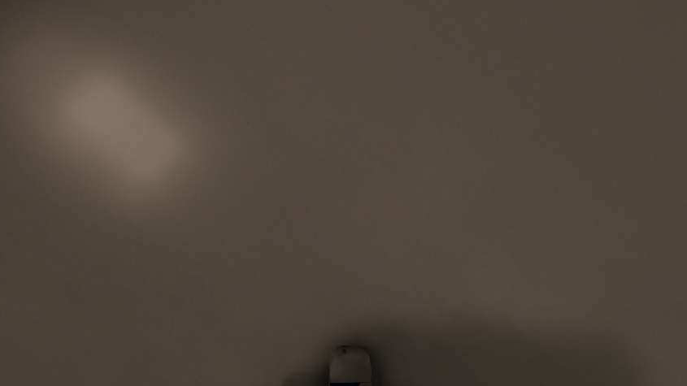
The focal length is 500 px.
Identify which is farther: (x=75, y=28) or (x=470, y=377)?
(x=470, y=377)

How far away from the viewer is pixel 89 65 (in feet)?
0.591

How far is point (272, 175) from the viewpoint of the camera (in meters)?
0.188

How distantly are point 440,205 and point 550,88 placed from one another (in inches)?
2.32

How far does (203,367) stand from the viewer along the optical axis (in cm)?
19.6

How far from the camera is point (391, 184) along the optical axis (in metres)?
0.191

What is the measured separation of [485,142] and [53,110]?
160mm

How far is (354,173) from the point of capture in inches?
7.45

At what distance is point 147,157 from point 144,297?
0.054 meters

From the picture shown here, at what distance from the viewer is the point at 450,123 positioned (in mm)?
189

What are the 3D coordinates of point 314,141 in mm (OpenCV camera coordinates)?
(-11, -19, 187)

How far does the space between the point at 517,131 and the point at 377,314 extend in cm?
8.8

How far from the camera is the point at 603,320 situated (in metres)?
0.201

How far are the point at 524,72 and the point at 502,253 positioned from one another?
0.224 feet

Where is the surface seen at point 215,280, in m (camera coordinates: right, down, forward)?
(-0.050, 0.034, 0.192)

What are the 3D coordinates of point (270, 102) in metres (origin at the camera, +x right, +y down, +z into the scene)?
(-0.027, -0.033, 0.185)

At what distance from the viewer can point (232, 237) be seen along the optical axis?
0.624 ft

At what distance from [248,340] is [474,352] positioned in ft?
0.295

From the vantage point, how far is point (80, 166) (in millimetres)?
184
